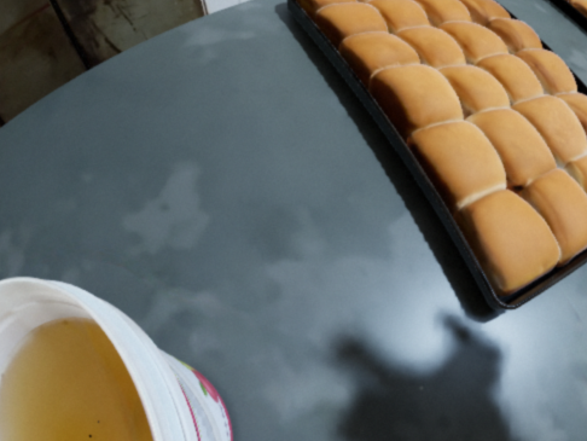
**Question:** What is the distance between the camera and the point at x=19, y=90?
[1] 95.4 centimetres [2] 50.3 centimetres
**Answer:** [1] 95.4 centimetres

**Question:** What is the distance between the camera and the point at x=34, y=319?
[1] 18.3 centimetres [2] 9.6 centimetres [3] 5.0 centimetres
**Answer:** [1] 18.3 centimetres

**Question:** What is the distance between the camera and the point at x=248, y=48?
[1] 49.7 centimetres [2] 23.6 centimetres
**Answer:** [1] 49.7 centimetres

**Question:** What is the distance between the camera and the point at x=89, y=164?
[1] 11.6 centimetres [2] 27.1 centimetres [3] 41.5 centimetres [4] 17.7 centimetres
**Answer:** [3] 41.5 centimetres

